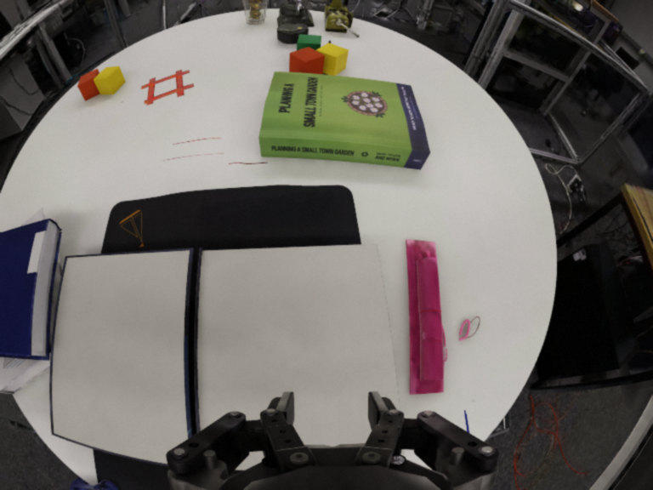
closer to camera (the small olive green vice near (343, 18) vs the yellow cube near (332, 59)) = The yellow cube
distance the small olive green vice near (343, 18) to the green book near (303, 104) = 42.1 cm
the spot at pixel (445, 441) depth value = 10.5 cm
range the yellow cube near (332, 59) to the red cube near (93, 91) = 56.3 cm
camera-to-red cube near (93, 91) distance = 47.2 cm
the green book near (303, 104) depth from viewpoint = 41.7 cm
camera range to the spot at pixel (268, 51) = 57.5 cm
